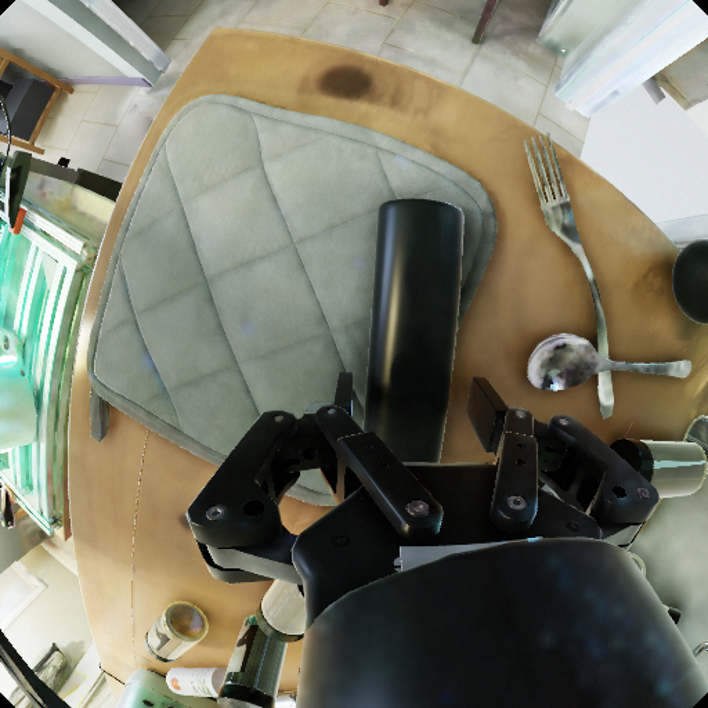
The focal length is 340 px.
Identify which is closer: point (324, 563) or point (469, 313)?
point (324, 563)

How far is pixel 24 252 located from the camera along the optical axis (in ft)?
1.012

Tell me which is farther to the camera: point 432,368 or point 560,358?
point 560,358

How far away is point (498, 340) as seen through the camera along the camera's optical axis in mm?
179

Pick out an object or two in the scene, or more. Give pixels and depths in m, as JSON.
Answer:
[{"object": "remote control", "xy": [405, 404], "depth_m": 0.156}, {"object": "spoon", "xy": [553, 358], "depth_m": 0.177}, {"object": "white printed container", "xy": [205, 681], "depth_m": 0.225}, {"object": "fork", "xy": [555, 209], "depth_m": 0.159}]

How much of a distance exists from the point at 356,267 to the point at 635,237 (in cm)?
19.3

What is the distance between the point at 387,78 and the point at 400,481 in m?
0.209

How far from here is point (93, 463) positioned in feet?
0.674

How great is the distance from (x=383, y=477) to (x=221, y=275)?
14.0 cm

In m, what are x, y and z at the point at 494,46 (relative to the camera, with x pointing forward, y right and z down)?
(0.837, 0.543, -1.189)

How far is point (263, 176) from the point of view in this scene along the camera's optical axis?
0.160 meters

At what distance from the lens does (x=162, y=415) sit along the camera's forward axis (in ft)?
0.610

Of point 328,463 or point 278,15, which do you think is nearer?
point 328,463

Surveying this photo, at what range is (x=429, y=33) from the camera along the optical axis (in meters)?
0.846

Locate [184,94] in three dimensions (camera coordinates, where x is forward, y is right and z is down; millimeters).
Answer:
(156, -111, -170)

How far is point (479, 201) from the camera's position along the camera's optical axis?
0.524 feet

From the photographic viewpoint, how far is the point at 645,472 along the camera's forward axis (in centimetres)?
14.8

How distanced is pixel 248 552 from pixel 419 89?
0.230 m
